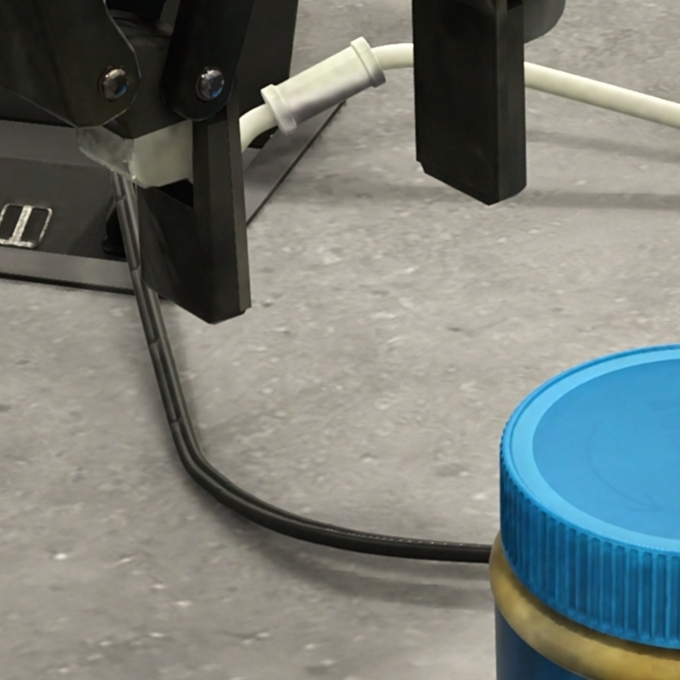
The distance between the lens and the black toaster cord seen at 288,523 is 73.7 centimetres.
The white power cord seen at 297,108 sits 91.4 centimetres from the camera.
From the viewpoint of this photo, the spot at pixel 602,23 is 100.7 centimetres away.
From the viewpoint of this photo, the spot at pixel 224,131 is 49.1 centimetres away.
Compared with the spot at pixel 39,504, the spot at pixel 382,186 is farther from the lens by 14.6 centimetres.
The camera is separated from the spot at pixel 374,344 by 82.7 centimetres.
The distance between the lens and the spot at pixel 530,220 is 88.7 centimetres.
